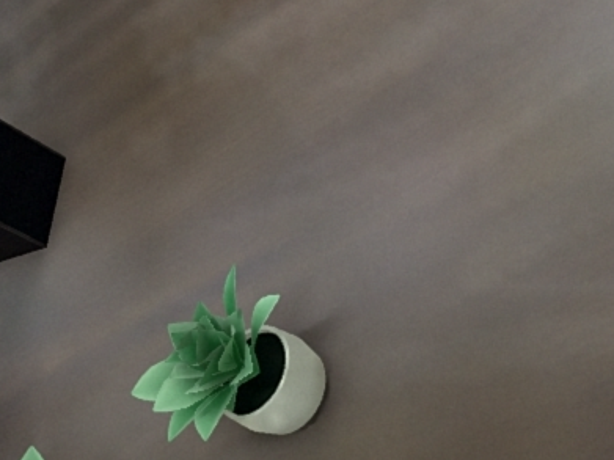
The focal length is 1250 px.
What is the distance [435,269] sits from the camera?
75.0cm

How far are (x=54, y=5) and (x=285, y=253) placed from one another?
18.72 inches

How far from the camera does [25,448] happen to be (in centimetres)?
94.3

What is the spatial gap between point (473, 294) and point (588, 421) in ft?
0.384

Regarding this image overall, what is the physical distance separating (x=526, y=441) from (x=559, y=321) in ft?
0.227

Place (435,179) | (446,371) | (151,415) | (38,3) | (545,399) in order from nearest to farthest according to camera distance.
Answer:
(545,399) < (446,371) < (435,179) < (151,415) < (38,3)

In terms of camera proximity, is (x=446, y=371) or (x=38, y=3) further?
(x=38, y=3)

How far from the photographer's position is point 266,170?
89.5 centimetres

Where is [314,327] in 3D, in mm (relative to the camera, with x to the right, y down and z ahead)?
(5, 62, 797)

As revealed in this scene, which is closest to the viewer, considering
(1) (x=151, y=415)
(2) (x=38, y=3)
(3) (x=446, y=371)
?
(3) (x=446, y=371)

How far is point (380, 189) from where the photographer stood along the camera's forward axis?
0.810 metres

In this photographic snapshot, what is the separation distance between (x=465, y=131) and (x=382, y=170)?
6.5 cm

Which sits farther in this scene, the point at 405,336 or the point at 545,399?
the point at 405,336

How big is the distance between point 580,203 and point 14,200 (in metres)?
0.504

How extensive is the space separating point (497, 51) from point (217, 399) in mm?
280

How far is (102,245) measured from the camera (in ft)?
3.241

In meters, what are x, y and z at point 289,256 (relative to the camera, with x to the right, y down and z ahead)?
(-0.011, 0.018, 0.841)

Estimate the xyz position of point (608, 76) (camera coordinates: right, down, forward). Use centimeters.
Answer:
(17.6, -9.0, 72.4)

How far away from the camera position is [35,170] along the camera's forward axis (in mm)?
1047

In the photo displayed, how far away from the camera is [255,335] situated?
73.7cm

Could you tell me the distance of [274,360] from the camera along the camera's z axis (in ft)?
2.467

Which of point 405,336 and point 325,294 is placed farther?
point 325,294

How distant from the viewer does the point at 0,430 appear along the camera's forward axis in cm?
97.3
